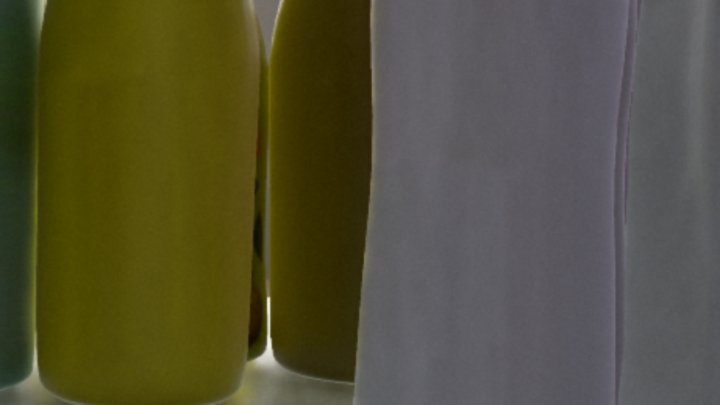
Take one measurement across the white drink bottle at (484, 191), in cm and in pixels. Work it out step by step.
True span: about 5.4 cm
Endpoints: (370, 187), (613, 196)
Span in pixels = sqrt((613 - 370)^2 + (196 - 187)^2) = 243 px
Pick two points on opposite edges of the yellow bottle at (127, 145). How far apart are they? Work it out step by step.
True span: about 6.4 cm
Endpoints: (37, 145), (255, 146)
Span in pixels = sqrt((255 - 37)^2 + (146 - 145)^2) = 218 px
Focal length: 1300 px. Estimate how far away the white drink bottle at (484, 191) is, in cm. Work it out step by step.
Depth = focal length * true span / span in pixels = 1300 * 5.4 / 243 = 28.9 cm
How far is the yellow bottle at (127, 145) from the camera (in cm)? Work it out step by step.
Depth = focal length * true span / span in pixels = 1300 * 6.4 / 218 = 38.2 cm
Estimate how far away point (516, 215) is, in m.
0.275
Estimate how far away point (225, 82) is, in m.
0.370
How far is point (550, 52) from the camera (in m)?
0.273
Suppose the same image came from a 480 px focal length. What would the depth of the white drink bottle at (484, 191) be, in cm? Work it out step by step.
Depth = focal length * true span / span in pixels = 480 * 5.4 / 243 = 10.7 cm
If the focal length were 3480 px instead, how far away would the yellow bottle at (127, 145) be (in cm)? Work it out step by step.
Depth = focal length * true span / span in pixels = 3480 * 6.4 / 218 = 102.2 cm
